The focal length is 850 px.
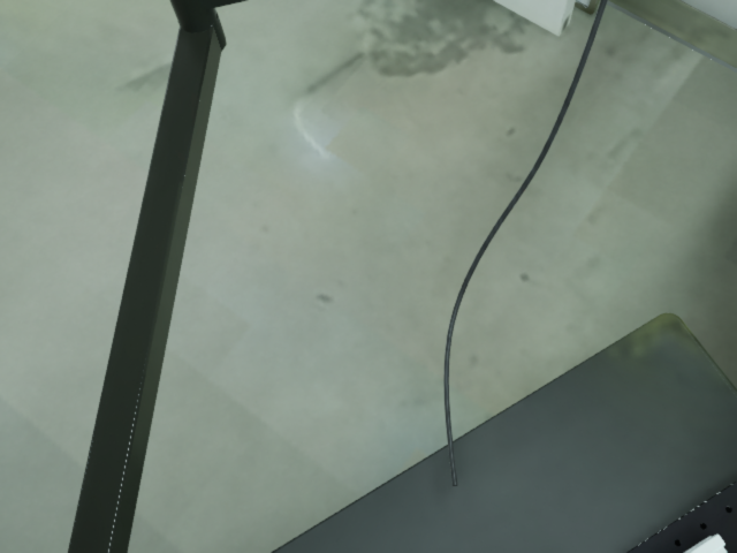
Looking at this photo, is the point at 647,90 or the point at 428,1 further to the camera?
the point at 428,1

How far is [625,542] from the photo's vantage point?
67.9 cm

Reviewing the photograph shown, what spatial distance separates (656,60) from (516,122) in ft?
1.11

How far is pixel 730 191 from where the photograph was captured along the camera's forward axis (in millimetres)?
1663

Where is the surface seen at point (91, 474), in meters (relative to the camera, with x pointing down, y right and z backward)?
(0.098, -0.138, -0.421)

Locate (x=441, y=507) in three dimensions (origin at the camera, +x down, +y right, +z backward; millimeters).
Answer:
(190, 60, -696)

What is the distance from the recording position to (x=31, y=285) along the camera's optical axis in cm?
165.4

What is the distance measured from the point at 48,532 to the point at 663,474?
1.15m

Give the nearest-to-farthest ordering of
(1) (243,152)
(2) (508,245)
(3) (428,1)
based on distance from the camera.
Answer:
(2) (508,245) → (1) (243,152) → (3) (428,1)

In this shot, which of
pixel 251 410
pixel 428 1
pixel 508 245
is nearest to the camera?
pixel 251 410

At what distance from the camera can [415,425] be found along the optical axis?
1515mm

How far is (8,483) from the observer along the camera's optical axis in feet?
4.95

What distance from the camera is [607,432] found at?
2.346 feet

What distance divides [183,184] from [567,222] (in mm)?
1272

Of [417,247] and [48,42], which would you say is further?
[48,42]

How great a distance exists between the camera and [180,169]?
1.585 ft

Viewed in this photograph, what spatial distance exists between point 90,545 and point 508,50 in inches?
62.84

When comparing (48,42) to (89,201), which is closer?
(89,201)

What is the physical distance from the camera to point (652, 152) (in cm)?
170.5

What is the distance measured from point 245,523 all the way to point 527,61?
1.09 m

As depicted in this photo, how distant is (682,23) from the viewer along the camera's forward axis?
1.75m

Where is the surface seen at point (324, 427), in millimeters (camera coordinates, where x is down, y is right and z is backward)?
(272, -80, -1520)

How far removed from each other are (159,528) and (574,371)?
0.97 metres
